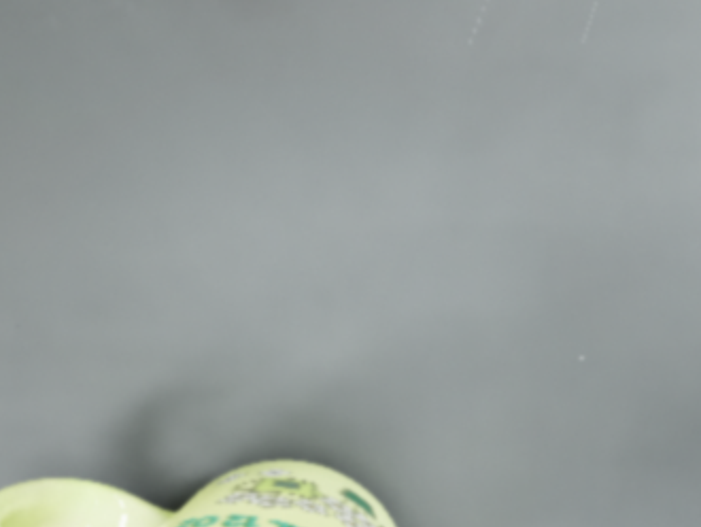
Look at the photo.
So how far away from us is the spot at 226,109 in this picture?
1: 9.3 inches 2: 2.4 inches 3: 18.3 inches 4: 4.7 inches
1
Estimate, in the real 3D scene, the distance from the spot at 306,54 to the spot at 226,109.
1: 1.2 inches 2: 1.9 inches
1
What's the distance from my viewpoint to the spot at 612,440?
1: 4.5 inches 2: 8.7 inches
2
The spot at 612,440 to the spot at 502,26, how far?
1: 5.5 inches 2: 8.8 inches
1
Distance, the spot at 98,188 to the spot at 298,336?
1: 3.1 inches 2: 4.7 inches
1
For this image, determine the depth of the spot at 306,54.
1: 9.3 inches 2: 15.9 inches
1
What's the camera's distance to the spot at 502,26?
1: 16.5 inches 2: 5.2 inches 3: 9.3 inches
3
